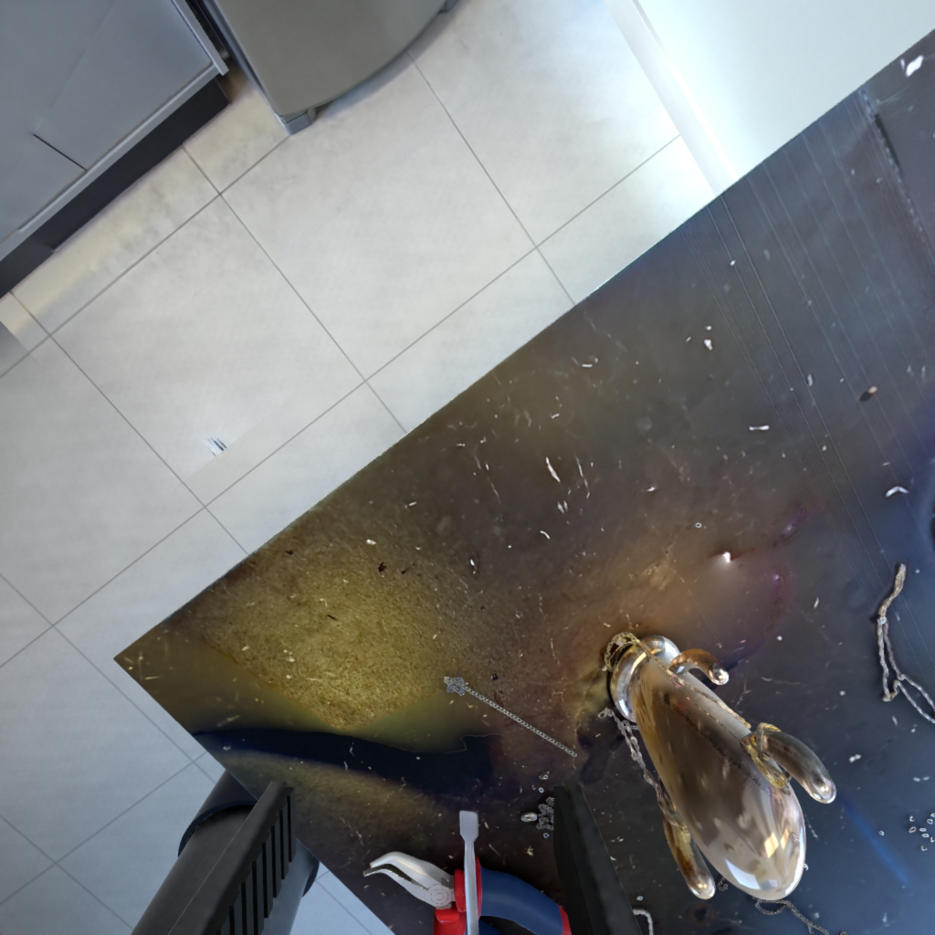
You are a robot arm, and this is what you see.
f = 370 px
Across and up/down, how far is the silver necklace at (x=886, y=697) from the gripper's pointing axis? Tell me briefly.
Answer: It's 31.2 centimetres right and 6.8 centimetres down.
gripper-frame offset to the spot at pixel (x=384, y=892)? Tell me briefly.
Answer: Shift 4.9 centimetres left, 21.9 centimetres down and 14.2 centimetres forward.
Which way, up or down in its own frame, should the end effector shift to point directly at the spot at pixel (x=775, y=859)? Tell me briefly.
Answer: Go down.
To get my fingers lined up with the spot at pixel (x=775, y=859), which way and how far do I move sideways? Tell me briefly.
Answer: That's 13.3 centimetres right.
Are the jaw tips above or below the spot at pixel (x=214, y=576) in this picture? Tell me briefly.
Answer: In the picture, the jaw tips are below the spot at pixel (x=214, y=576).
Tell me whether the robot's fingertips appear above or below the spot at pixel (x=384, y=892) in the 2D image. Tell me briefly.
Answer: In the 2D image, the robot's fingertips are above the spot at pixel (x=384, y=892).
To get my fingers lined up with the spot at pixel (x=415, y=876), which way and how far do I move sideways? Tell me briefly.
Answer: That's 2.3 centimetres left.
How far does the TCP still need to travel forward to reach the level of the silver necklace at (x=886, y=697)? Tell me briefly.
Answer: The silver necklace at (x=886, y=697): 13.9 centimetres.
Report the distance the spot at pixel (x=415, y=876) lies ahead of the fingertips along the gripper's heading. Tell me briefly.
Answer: 12.1 centimetres.
